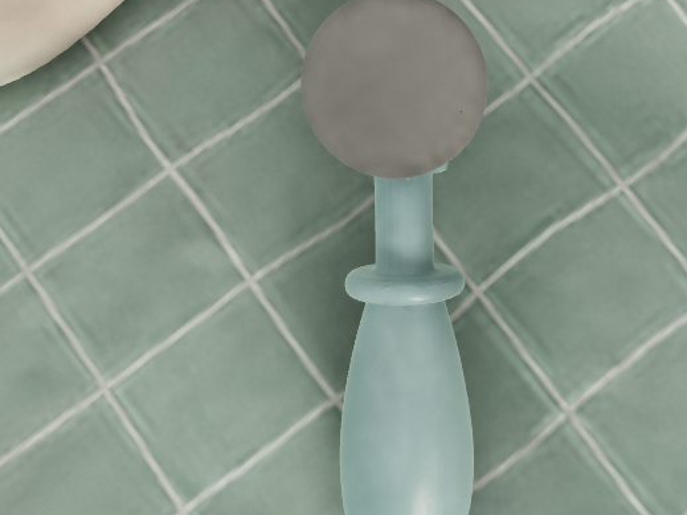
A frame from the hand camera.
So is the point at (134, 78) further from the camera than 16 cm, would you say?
Yes.
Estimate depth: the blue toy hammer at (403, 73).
Approx. 12.6 cm.
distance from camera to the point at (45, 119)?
Approx. 21.5 cm.
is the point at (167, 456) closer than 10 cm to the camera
No.
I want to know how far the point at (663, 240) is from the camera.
Approx. 18.5 cm.
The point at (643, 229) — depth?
Approx. 18.6 cm.
